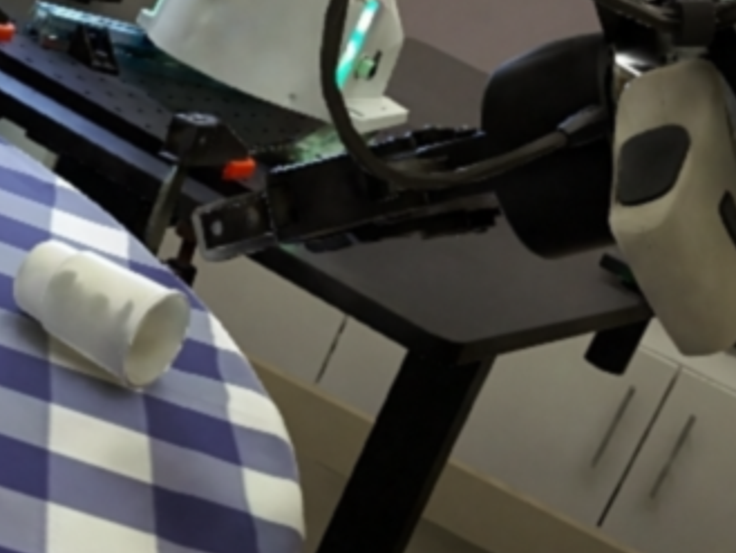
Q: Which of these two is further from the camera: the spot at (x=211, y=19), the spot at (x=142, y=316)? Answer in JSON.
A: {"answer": "spot at (x=211, y=19)"}
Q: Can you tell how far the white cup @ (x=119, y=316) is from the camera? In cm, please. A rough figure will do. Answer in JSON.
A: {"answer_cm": 73}
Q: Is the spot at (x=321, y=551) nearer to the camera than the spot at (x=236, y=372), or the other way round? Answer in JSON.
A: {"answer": "spot at (x=236, y=372)"}
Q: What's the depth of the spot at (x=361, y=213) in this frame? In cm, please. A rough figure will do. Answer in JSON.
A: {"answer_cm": 63}
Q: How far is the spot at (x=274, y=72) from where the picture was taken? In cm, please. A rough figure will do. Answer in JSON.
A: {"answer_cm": 118}
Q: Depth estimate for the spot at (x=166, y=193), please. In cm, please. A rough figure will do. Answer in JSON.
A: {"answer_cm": 103}
